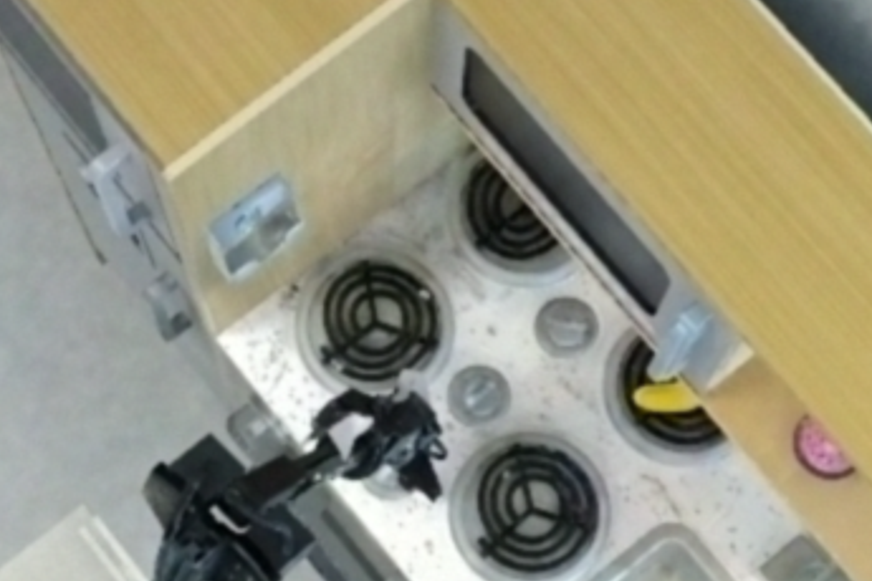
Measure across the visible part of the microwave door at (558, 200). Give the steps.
Physical size ~ 31.0 cm
Opposite edges: (434, 59), (714, 379)
Size in pixels = sqrt((714 - 434)**2 + (379 - 59)**2) = 425 px
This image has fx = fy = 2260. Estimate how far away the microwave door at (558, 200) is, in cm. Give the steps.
Depth = focal length * physical size / size in pixels = 2260 * 31.0 / 425 = 164.8 cm
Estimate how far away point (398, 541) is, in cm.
186.7
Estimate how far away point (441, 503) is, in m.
1.875
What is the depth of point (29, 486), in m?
2.498
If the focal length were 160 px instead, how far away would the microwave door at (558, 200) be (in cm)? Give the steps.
Depth = focal length * physical size / size in pixels = 160 * 31.0 / 425 = 11.7 cm
